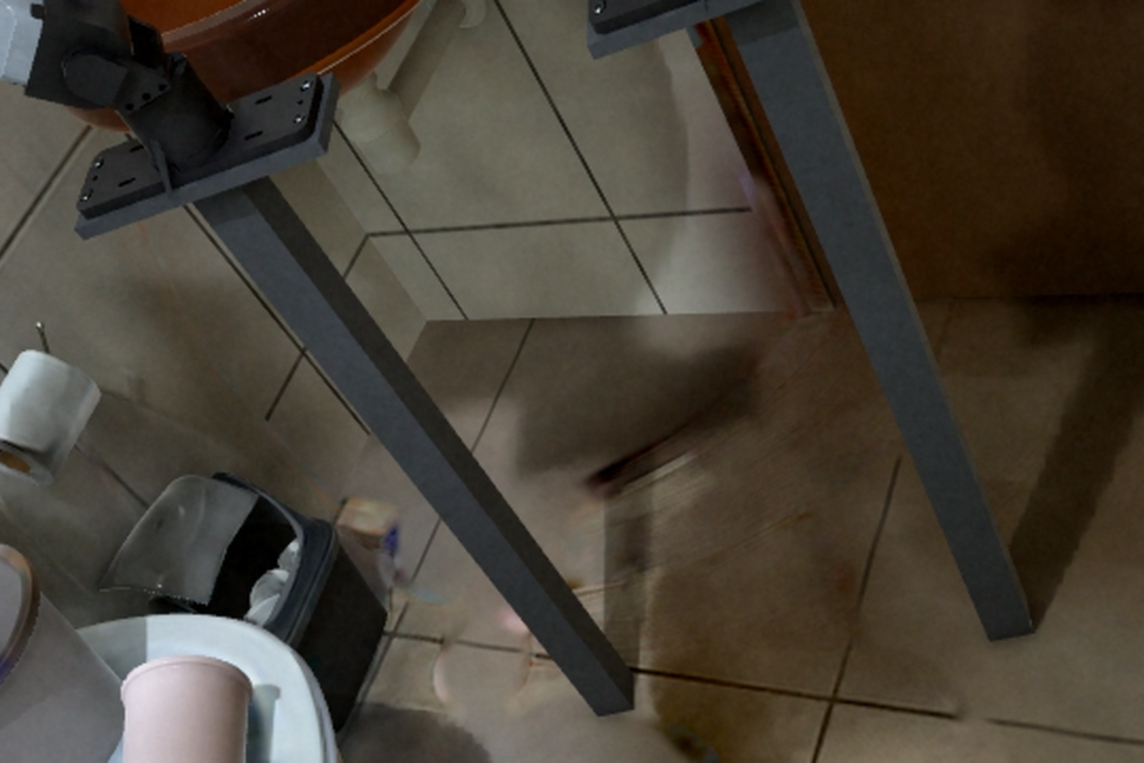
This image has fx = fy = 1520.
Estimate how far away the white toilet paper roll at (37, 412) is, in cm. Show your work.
True span ≈ 13.4 cm
Edges: (4, 472), (66, 362)
Apparent span = sqrt((66 - 4)^2 + (472 - 362)^2) = 126 px
Depth = focal length * true span / apparent span = 1520 * 13.4 / 126 = 161.7 cm
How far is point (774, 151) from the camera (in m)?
1.68
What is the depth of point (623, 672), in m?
1.60
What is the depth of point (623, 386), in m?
1.93
